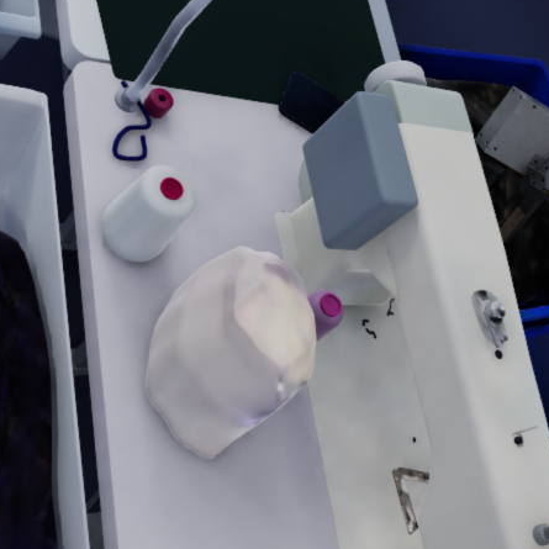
Operator: what is distance of the white sewing machine @ (388,230) to the camera
[inches] No need to be exact.
Robot: 40 inches.
Operator: What is the depth value of the dark blue cord @ (123,158) in inches? No need to be exact.
Robot: 42 inches.
Operator: How far from the camera would you say the white thread cone @ (149,221) is in inches? No need to be exact.
Robot: 38 inches.
Operator: What's the distance to the small magenta spool @ (162,98) from the camera position in inches? No need to be exact.
Robot: 44 inches.
